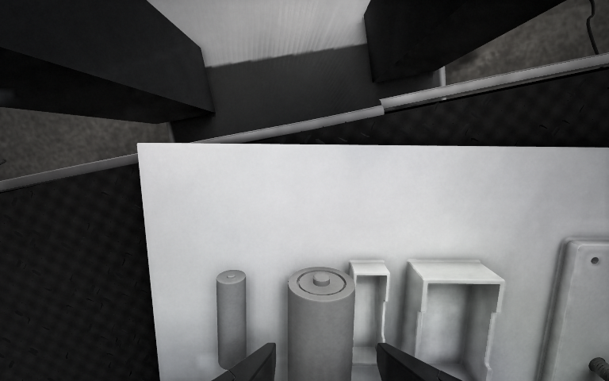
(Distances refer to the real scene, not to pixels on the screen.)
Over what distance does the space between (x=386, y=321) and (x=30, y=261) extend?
8.19 inches

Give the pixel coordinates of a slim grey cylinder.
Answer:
[235,290]

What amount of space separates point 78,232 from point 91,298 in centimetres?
4.2

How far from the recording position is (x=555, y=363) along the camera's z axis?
15.2 centimetres

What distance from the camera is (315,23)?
592 mm

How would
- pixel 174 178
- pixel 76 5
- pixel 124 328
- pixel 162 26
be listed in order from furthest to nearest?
pixel 162 26 > pixel 76 5 > pixel 124 328 > pixel 174 178

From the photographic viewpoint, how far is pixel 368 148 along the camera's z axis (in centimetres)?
13.9

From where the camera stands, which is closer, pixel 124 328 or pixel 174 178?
pixel 174 178

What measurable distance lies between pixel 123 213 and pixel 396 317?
0.541 ft

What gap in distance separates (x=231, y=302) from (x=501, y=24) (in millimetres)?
441

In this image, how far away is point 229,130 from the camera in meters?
0.634

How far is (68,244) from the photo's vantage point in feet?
0.512

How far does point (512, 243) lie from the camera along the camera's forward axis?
0.483ft

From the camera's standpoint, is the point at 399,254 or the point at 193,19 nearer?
the point at 399,254

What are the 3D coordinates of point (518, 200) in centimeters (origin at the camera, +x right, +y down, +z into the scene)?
(11.2, 0.5, 14.3)

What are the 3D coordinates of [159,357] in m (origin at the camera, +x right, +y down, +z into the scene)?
(-0.085, 0.098, 0.161)

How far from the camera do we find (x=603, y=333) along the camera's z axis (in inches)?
5.82

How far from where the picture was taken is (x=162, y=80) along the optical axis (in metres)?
0.401

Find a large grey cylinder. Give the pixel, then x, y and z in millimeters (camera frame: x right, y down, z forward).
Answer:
(321, 336), at (8, 64, 121)
